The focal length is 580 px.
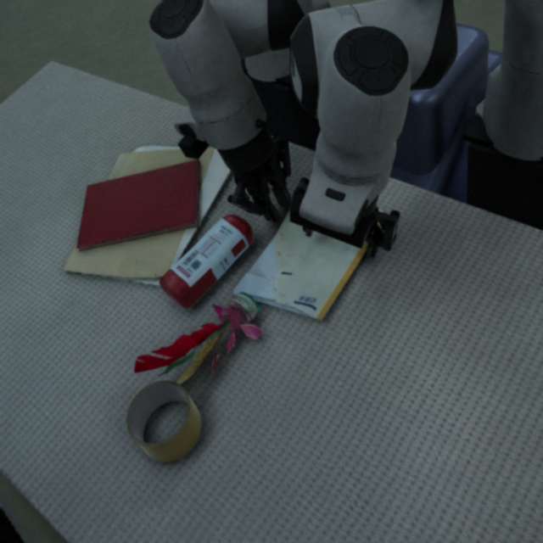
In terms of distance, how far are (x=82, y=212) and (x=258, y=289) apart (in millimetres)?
374

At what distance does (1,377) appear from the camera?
2.849 ft

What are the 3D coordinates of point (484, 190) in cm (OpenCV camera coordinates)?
(34.8, -13.2, 94.0)

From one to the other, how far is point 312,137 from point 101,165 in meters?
0.429

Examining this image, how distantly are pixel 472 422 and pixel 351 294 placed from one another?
0.227 metres

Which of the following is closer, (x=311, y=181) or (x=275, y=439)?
(x=311, y=181)

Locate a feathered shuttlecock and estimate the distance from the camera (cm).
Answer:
(238,307), 77.7 cm

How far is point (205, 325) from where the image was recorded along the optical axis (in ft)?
2.543

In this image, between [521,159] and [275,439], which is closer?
[275,439]

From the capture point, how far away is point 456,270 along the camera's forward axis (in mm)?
771

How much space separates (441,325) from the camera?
0.732 m

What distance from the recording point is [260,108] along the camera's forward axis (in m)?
0.742

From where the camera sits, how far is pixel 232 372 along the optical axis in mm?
772

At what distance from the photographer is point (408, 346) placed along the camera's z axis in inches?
28.65

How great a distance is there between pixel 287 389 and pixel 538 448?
0.294 meters

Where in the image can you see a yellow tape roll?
(152, 392)

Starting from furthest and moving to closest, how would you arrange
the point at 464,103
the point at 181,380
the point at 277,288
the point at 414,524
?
the point at 464,103
the point at 277,288
the point at 181,380
the point at 414,524

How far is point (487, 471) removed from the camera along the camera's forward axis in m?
0.624

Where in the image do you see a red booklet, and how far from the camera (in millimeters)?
(137, 204), 972 millimeters

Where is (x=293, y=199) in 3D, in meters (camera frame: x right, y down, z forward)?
(0.030, -0.095, 0.761)
